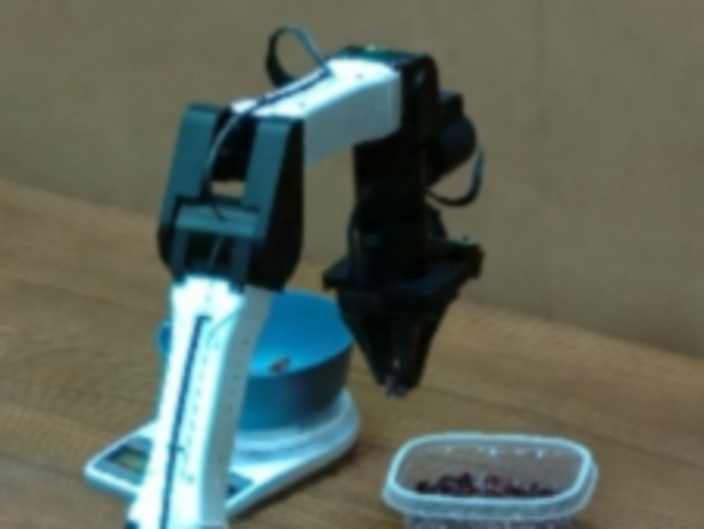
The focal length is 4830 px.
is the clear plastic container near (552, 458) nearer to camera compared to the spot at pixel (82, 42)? Yes
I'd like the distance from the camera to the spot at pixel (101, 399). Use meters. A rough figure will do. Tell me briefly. 4.2 metres.
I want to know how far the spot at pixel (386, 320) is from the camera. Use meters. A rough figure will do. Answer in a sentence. It's roughly 3.9 metres from the lens.
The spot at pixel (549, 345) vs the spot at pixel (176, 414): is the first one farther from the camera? Yes
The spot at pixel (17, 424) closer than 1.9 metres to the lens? No
